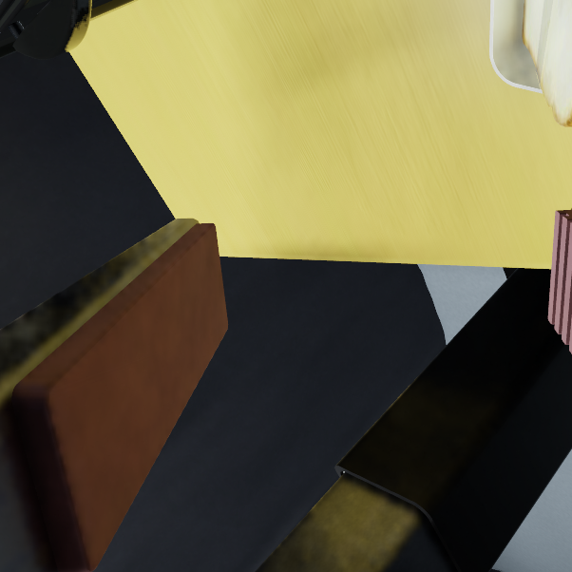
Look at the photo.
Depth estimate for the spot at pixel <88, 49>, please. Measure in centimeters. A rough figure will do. 86
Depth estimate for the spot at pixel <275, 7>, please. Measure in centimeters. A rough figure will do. 54
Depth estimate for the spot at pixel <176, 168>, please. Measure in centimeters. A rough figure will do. 89
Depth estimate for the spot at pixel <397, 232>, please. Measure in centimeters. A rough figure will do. 60
